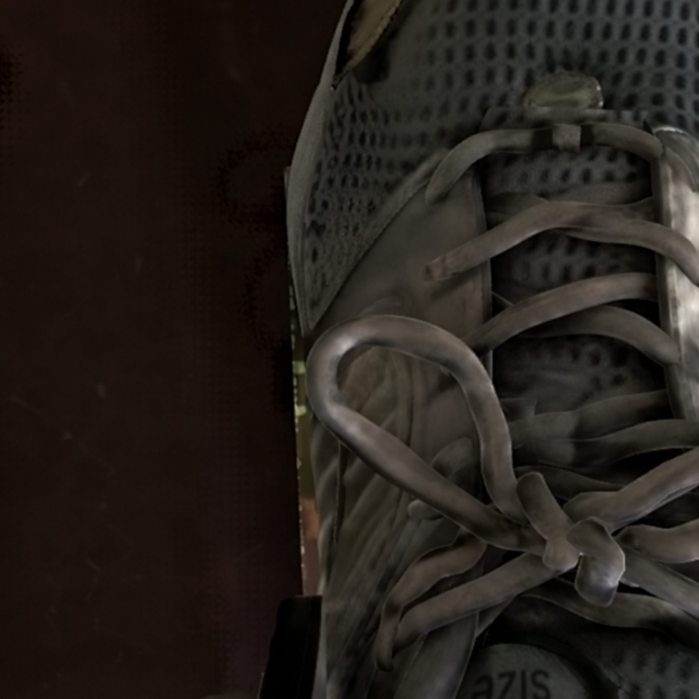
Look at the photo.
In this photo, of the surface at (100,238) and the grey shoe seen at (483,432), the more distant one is the surface at (100,238).
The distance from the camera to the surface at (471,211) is 156 mm.
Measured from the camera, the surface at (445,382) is 149 mm away.
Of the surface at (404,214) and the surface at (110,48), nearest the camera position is the surface at (404,214).
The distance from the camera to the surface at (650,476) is 116 mm.
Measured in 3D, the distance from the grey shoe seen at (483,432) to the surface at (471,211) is 47 mm.
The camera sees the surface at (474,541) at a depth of 128 mm.
